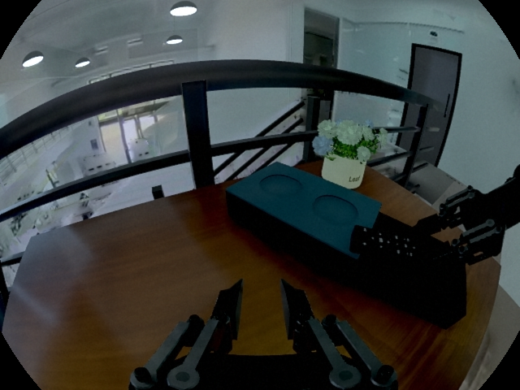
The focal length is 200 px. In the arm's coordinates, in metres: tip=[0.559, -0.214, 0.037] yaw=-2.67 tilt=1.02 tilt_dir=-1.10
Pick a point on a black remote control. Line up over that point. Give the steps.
Black remote control: pixel (366, 236)
Going straight down, the gripper lands at: (260, 321)
Offset right in the picture ≈ 0.120 m
Offset up in the picture ≈ 0.055 m
Picture right, in the arm's axes = (cos(yaw), sin(yaw)) = (cos(-2.67), sin(-2.67)) = (-0.891, -0.454)
Picture up, in the arm's axes = (-sin(yaw), cos(yaw)) = (0.454, -0.891)
Move = offset right × picture right + offset up × picture up = 0.120 × (-0.891, -0.454) + 0.055 × (0.454, -0.891) = (-0.082, -0.103) m
New position = tip + move = (0.559, -0.214) + (-0.082, -0.103) = (0.477, -0.317) m
Distance to move = √((-0.082)² + (-0.103)²) = 0.132 m
Lined up to begin with (within 0.02 m)? 0.132 ≥ 0.02, so no
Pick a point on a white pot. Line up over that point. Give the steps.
White pot: pixel (350, 153)
Going straight down, the gripper lands at: (260, 321)
Offset right in the picture ≈ 0.217 m
Offset up in the picture ≈ 0.340 m
Picture right, in the arm's axes = (cos(yaw), sin(yaw)) = (cos(-2.67), sin(-2.67)) = (-0.891, -0.454)
Picture up, in the arm's axes = (-sin(yaw), cos(yaw)) = (0.454, -0.891)
Move = offset right × picture right + offset up × picture up = 0.217 × (-0.891, -0.454) + 0.340 × (0.454, -0.891) = (-0.039, -0.401) m
New position = tip + move = (0.559, -0.214) + (-0.039, -0.401) = (0.520, -0.615) m
Distance to move = √((-0.039)² + (-0.401)²) = 0.403 m
Lined up to begin with (within 0.02 m)? 0.403 ≥ 0.02, so no
